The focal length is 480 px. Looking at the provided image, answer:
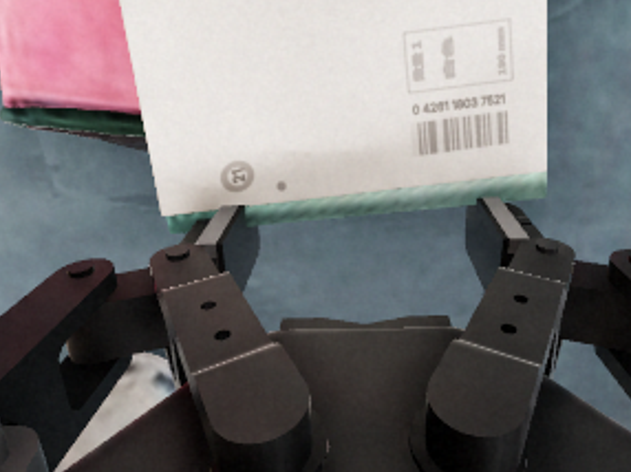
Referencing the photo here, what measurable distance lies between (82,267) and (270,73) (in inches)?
2.51

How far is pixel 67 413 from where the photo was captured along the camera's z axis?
0.325 ft

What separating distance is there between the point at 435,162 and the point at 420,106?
0.65 inches

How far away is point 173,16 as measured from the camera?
0.402 ft

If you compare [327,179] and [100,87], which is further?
[100,87]

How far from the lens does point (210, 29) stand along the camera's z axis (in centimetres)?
12.3

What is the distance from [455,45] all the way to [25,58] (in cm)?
13.4

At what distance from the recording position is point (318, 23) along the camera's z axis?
12.1 cm

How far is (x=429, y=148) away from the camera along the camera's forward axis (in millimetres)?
131

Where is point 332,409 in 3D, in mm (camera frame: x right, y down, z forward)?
(3, 24, 72)

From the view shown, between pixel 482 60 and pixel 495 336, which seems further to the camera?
pixel 482 60

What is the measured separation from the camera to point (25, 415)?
0.09 meters

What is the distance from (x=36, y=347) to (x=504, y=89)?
0.391ft

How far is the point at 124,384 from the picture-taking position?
7.48 inches

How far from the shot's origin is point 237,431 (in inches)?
2.34

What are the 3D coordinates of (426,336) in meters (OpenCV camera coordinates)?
(0.020, 0.016, 0.084)

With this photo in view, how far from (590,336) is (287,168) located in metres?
0.09

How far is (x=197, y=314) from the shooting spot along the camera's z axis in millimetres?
84

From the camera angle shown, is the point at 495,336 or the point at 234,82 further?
the point at 234,82

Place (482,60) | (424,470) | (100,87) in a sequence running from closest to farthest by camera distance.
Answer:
1. (424,470)
2. (482,60)
3. (100,87)

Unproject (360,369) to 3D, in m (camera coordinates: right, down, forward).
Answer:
(0.008, 0.020, 0.079)

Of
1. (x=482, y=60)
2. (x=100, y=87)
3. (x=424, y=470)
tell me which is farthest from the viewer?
(x=100, y=87)
